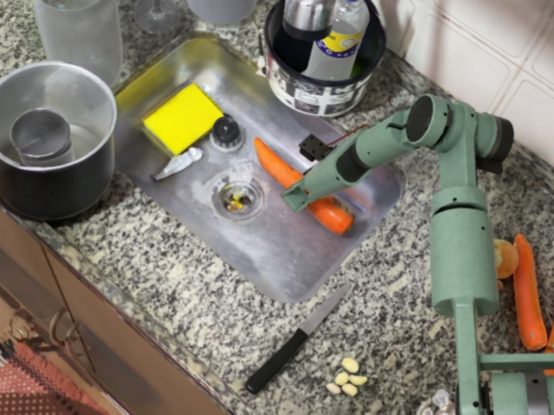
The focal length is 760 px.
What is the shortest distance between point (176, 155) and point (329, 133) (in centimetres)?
23.5

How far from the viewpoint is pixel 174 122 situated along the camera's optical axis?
3.843 ft

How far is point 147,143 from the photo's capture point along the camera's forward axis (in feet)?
3.87

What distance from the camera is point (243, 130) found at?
1.21m

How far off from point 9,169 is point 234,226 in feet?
1.19

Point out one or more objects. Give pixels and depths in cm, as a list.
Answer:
- white scrap (180, 162): 115.9 cm
- large orange carrot (328, 207): 108.0 cm
- clear stemmed glass goblet (156, 20): 112.9 cm
- yellow sponge (195, 119): 117.6 cm
- sink plug (231, 133): 116.6 cm
- large black pot (70, 188): 90.8 cm

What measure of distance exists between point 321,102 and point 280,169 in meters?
0.13

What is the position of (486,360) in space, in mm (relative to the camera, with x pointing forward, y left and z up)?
(689, -190, -139)

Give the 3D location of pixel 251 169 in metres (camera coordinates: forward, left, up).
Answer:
(1.181, 0.040, 0.060)

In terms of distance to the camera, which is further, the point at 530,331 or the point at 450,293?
the point at 530,331

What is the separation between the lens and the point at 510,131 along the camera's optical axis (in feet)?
2.69

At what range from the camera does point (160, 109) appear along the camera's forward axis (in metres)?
1.18

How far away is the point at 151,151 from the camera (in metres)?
1.17

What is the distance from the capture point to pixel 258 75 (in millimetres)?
1146

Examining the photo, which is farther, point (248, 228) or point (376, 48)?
point (248, 228)

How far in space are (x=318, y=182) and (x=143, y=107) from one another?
0.35 m

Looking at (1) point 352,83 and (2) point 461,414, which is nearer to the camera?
(2) point 461,414

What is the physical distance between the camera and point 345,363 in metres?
0.91
